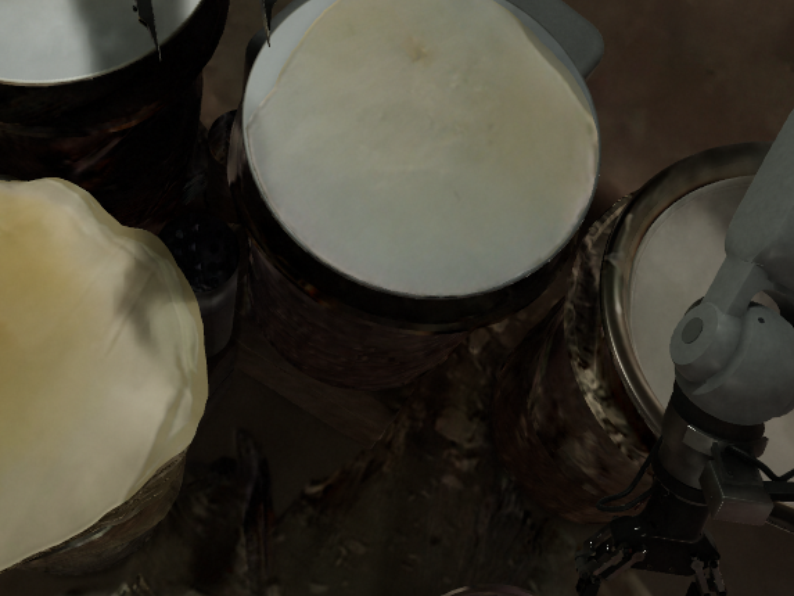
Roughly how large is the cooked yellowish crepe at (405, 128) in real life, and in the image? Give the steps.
Physical span ≈ 36.3 cm
Endpoints: (291, 52), (567, 237)
Span in pixels = √((567 − 291)² + (237 − 52)²) = 332 px
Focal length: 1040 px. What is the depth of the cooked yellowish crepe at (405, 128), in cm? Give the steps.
Distance = focal length × physical span / span in pixels = 1040 × 36.3 / 332 = 113.7 cm
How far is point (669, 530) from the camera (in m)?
0.86
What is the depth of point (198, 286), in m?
1.27
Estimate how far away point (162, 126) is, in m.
1.34
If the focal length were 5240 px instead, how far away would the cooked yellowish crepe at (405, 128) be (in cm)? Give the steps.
Distance = focal length × physical span / span in pixels = 5240 × 36.3 / 332 = 572.9 cm
